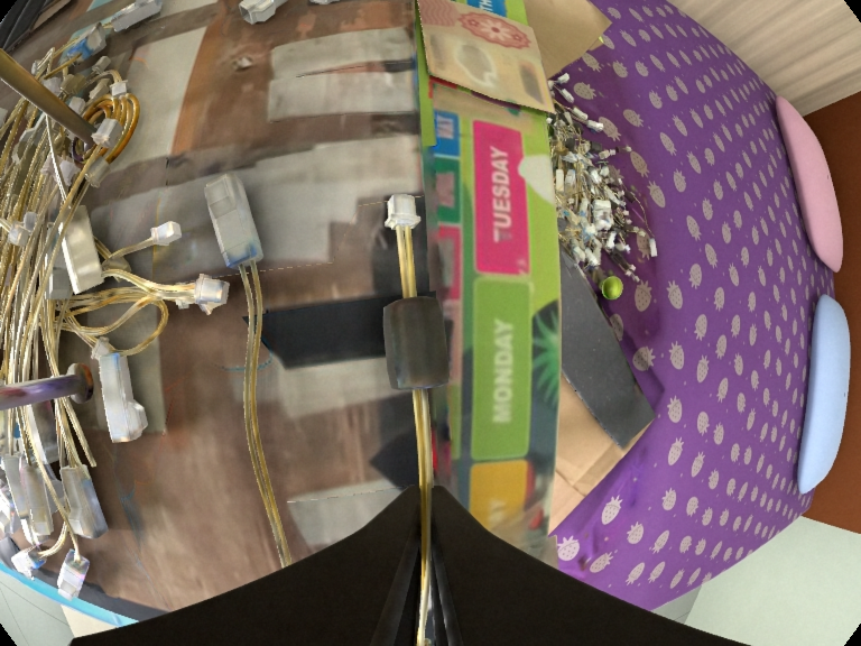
Along the gripper's pointing direction, the beige banknote lies ahead of the fingertips by 9 centimetres.
Along the gripper's pointing direction, the golden coil at (x=104, y=103) lies ahead of the fingertips by 2 centimetres.
The left-right offset of the wire connector at (x=238, y=239) with respect to the end effector is 5 centimetres left.
The wire connector at (x=238, y=239) is at a depth of 8 centimetres.
In the eye-in-hand camera, the up/down gap between the gripper's aim and the wire connector at (x=238, y=239) is 6 centimetres up.
Lining the jaws up with the golden coil at (x=104, y=103) requires a translation of 12 centimetres left and 13 centimetres up.
The lateral move that lines the hand up with the beige banknote is 3 centimetres right.
Pointing the TCP at the beige banknote means moving it in the image up.
